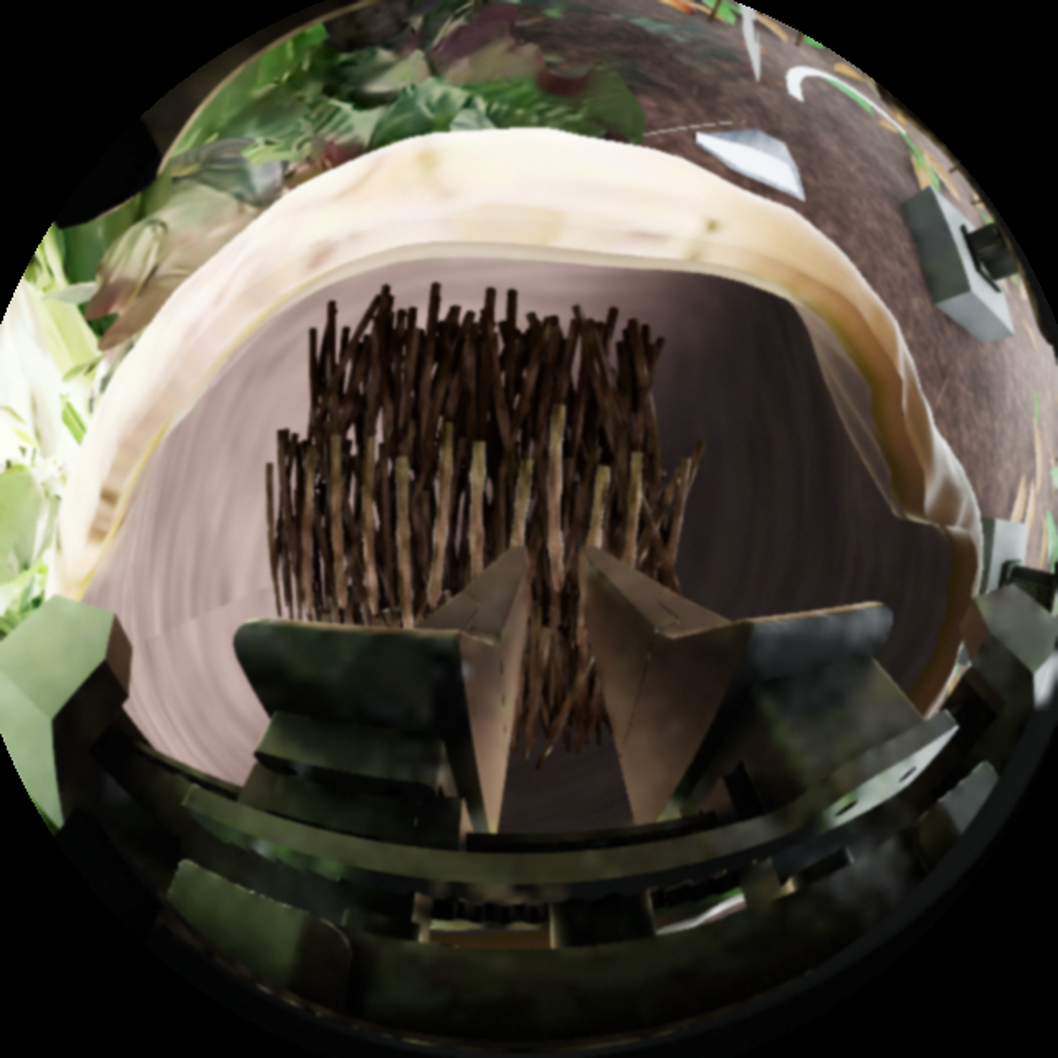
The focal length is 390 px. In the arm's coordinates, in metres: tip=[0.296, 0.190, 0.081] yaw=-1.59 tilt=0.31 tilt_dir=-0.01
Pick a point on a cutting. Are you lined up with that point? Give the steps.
Cutting: at (559, 417)
Going straight down, the gripper lands at: (540, 532)
Offset right in the image ≈ 0.008 m
Offset up in the image ≈ 0.053 m
Image right, in the arm's axes = (cos(yaw), sin(yaw)) = (cos(-1.59), sin(-1.59)) = (-0.019, -1.000)
Image up, in the arm's axes = (-sin(yaw), cos(yaw)) = (1.000, -0.019)
Move = offset right * image right + offset up * image up = 0.008 * (-0.019, -1.000) + 0.053 * (1.000, -0.019) = (0.053, -0.009) m
Target = tip + move = (0.296, 0.190) + (0.053, -0.009) = (0.349, 0.181) m
Length of the move = sqrt(0.053^2 + (-0.009)^2) = 0.054 m
Lined up (within 0.02 m)? 0.054 >= 0.02, so no
